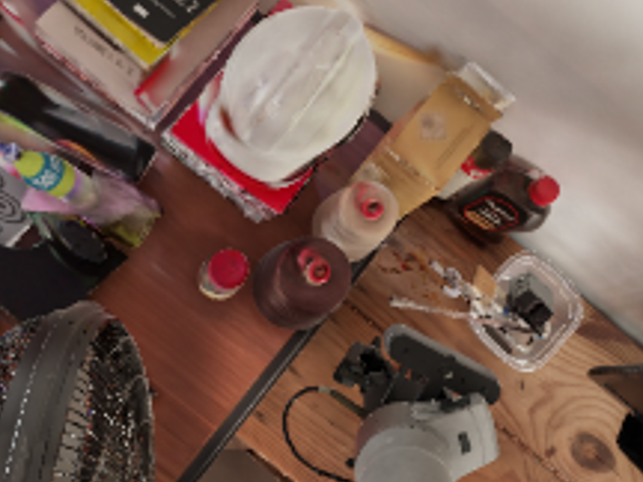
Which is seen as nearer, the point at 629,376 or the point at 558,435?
the point at 629,376

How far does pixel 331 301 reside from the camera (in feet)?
5.442

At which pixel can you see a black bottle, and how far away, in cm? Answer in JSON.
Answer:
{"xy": [31, 105], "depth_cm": 168.5}

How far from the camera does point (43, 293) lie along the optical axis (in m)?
1.697

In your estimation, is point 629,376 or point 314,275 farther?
point 629,376

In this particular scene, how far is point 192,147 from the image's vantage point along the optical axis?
1.655 meters

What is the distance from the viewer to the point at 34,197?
167.4cm

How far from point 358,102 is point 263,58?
0.147m

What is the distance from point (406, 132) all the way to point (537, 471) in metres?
0.671

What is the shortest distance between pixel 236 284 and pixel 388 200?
0.257 metres

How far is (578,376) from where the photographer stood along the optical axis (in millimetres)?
1974

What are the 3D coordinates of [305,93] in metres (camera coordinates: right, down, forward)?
(-0.020, -0.199, 1.526)

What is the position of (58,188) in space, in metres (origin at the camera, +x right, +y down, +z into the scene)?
(-0.375, -0.076, 1.675)

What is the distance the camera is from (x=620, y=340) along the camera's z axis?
1.997 metres

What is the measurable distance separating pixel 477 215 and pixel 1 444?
1028 millimetres

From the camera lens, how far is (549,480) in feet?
6.329

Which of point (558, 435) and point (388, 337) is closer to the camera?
point (388, 337)

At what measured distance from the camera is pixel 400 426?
100.3 cm
